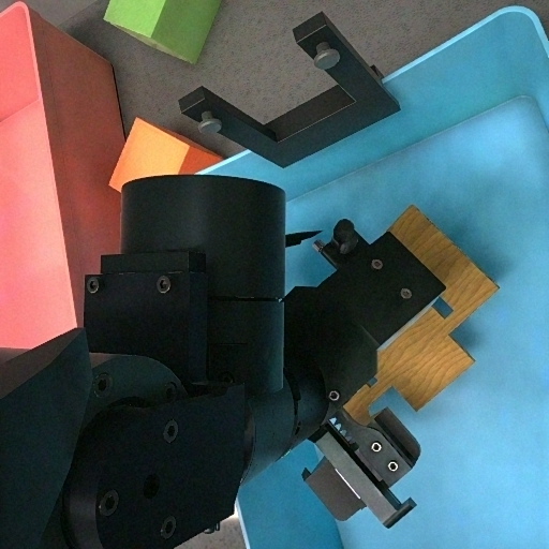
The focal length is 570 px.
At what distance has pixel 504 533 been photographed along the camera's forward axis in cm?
37.0

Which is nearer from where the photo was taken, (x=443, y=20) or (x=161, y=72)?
(x=443, y=20)

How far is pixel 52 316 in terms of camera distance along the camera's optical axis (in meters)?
0.582

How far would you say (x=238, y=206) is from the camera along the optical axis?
19.1 cm

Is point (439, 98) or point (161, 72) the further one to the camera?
point (161, 72)

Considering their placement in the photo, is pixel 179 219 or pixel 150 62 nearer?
pixel 179 219

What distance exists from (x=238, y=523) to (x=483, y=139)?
1.158ft

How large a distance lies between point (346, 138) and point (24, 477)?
0.333 meters

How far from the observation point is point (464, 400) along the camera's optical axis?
1.264 ft

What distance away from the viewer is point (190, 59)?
50.5 centimetres

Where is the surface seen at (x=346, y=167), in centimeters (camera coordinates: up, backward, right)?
(7.9, -42.1, 5.3)

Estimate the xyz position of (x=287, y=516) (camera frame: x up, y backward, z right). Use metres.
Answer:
(-0.162, -0.383, 0.009)

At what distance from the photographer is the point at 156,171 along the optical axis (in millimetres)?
451

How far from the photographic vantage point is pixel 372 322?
0.270m

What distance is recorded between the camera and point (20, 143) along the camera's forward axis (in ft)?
2.025

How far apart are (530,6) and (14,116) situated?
51.6 centimetres

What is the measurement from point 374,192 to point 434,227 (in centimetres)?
8.8
